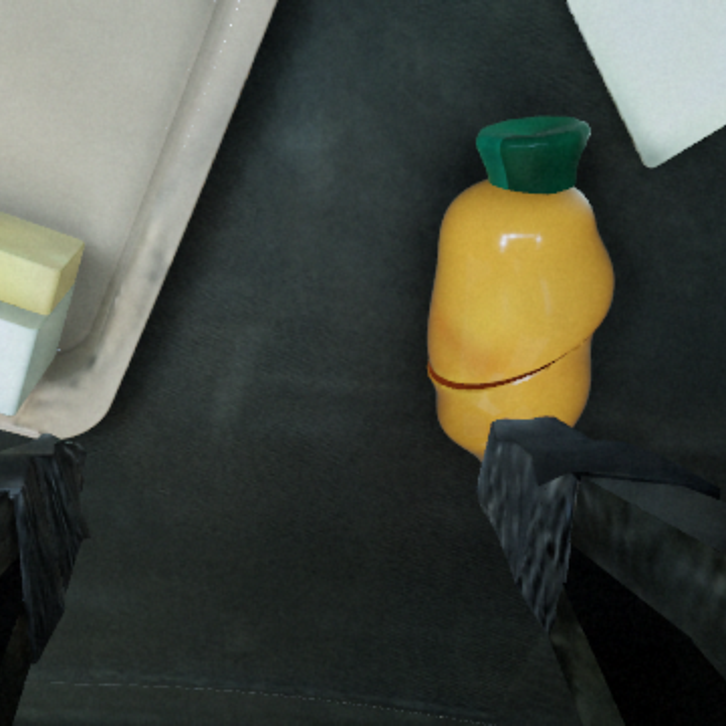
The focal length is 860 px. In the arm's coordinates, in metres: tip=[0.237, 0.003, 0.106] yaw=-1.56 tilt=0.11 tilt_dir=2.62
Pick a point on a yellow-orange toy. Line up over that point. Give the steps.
Yellow-orange toy: at (537, 315)
Spot straight below the gripper: (289, 286)
Error right in the image ≈ 0.049 m
Error up in the image ≈ 0.007 m (measured parallel to the ground, though from here the point appears below the landing spot)
Image right, in the arm's axes = (cos(yaw), sin(yaw)) = (cos(-1.56), sin(-1.56)) = (0.011, -1.000)
Image up, in the arm's axes = (-sin(yaw), cos(yaw)) = (1.000, 0.011)
Move = error right × image right + error up × image up = 0.049 × (0.011, -1.000) + 0.007 × (1.000, 0.011) = (0.008, -0.049) m
Goal = tip + move = (0.237, 0.003) + (0.008, -0.049) = (0.245, -0.046) m
Distance to move = √(0.008² + (-0.049)²) = 0.050 m
Lined up before the move (within 0.02 m)? 0.050 ≥ 0.02, so no
